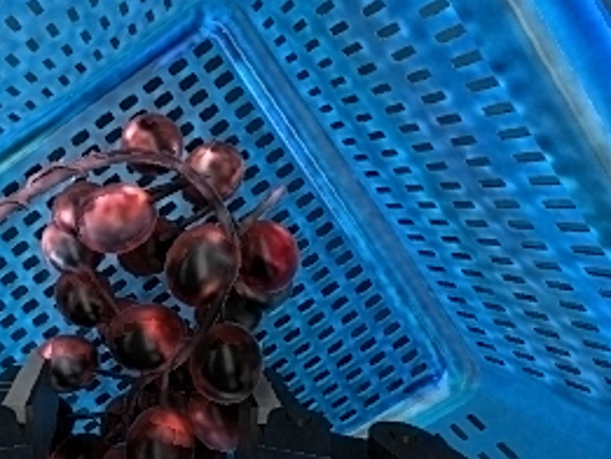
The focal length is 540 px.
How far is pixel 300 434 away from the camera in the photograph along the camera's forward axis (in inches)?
4.24

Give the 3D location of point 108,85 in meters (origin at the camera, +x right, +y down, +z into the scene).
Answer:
(-0.078, -0.057, 0.200)

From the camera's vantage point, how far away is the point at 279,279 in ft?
0.42

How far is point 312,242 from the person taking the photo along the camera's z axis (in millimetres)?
235

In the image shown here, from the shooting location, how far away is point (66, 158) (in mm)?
198

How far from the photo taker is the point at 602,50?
5.79 inches

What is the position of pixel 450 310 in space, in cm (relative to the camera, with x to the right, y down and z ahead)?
(5.0, 3.2, 24.3)

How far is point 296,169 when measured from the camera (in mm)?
228

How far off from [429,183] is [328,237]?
0.173 feet

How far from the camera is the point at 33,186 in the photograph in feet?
0.28

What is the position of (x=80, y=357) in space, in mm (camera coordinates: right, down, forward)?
(-59, 34, 130)

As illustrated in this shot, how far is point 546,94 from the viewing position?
5.69 inches

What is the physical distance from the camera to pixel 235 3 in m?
0.20
